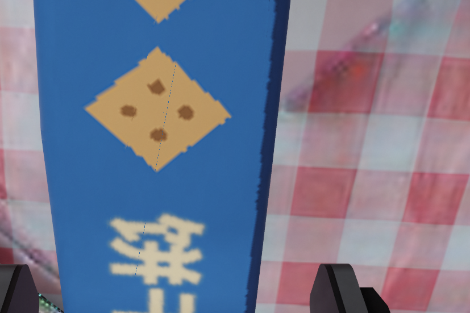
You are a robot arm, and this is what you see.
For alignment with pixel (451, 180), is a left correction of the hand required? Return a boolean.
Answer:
False
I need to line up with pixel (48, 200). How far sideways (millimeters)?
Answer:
Best guess: 72 millimeters to the left.
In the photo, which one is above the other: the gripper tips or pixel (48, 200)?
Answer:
Pixel (48, 200) appears above the gripper tips in the photo.
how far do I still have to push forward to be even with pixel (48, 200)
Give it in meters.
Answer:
0.102 meters or so.
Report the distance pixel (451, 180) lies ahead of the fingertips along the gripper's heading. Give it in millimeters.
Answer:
Close to 107 millimeters.
